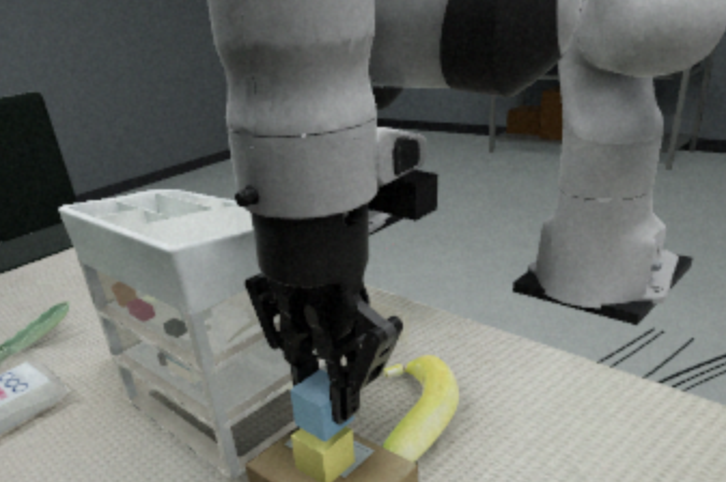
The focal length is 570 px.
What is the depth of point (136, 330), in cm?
56.7
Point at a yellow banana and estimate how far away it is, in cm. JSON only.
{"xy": [434, 384], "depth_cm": 59.5}
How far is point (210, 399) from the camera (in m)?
0.505
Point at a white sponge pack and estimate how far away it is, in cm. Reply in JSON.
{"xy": [18, 399], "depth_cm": 66.2}
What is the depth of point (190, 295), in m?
0.455
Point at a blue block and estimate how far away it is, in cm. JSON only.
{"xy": [313, 403], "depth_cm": 42.1}
